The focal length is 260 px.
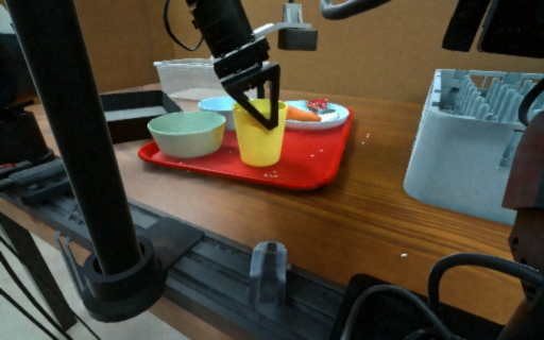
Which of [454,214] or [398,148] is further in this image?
[398,148]

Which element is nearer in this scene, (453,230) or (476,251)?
(476,251)

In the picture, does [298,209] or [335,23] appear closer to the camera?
[298,209]

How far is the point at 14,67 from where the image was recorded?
0.859 feet

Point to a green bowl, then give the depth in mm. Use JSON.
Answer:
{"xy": [187, 139], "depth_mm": 376}

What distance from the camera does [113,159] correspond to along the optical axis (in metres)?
0.150

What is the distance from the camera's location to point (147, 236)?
223 millimetres

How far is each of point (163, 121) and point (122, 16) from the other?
2.377 ft

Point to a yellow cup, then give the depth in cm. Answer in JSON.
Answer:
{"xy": [250, 141], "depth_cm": 35.5}

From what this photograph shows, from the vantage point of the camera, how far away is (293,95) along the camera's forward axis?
0.870m

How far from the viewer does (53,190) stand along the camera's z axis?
27.6 centimetres

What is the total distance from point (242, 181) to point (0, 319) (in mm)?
1272

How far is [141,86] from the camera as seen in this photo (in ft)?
3.313

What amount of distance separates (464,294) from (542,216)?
0.145 m

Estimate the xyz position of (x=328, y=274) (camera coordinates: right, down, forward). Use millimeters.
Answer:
(47, 86, 216)

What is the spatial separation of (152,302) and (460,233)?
11.15 inches

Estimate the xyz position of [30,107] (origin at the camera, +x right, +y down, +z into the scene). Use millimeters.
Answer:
(-656, -169, 712)

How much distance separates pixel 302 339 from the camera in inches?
6.17

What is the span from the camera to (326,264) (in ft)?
0.743

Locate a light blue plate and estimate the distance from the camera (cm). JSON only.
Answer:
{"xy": [344, 113], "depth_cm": 58.8}
